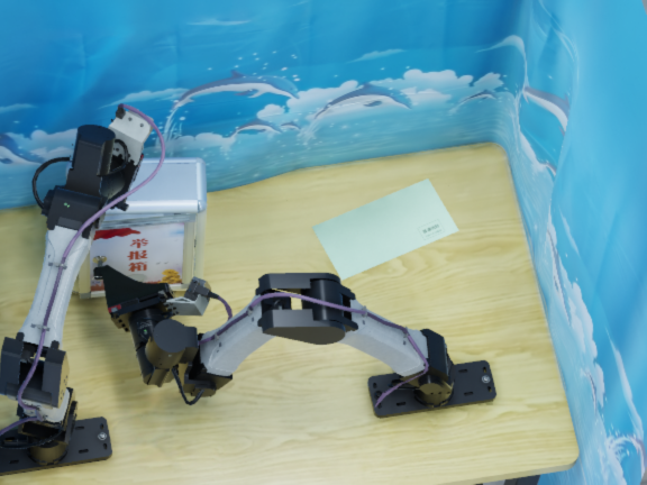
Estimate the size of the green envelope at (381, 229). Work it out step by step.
Actual size ≈ 21.6 cm
Edges: (327, 253), (443, 204)
Size in the image = √((443 - 327)² + (253 - 204)²) = 126 px
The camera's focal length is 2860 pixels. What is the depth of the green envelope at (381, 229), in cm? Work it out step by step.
Distance from the camera = focal length × actual size / size in the image = 2860 × 21.6 / 126 = 490.3 cm
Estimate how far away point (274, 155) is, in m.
4.665
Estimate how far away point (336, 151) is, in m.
4.702
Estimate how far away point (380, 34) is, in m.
4.344
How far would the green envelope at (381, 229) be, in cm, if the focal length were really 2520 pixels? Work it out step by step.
Distance from the camera = focal length × actual size / size in the image = 2520 × 21.6 / 126 = 432.0 cm
